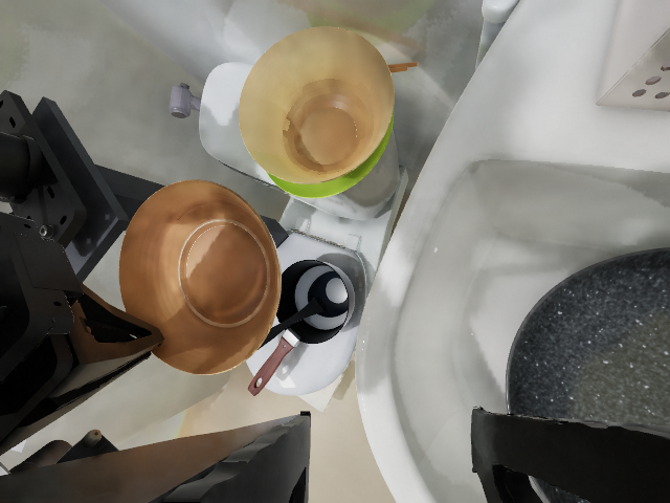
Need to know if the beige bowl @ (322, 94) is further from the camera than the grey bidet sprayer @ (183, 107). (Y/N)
N
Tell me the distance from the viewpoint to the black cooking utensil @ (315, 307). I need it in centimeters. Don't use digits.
Sixty-eight centimetres
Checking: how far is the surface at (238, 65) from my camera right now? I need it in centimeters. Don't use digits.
Forty-eight centimetres
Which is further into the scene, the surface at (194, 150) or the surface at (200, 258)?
The surface at (194, 150)
